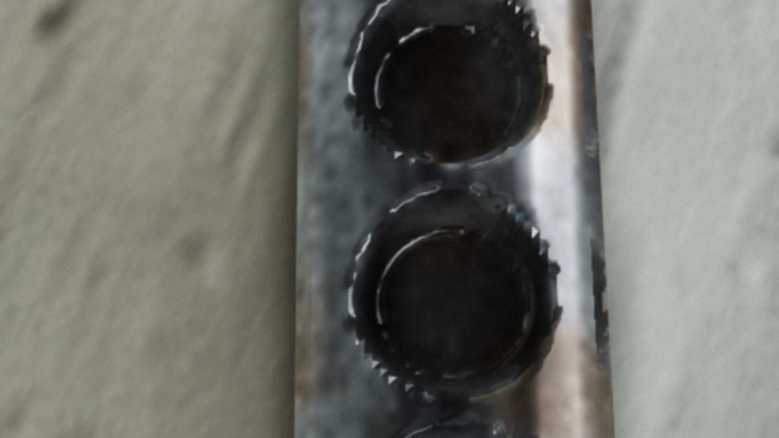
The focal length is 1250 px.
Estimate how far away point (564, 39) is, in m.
0.133
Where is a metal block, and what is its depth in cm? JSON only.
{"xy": [396, 182], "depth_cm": 12.5}
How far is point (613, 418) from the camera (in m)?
0.126
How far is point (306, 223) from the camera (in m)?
0.130
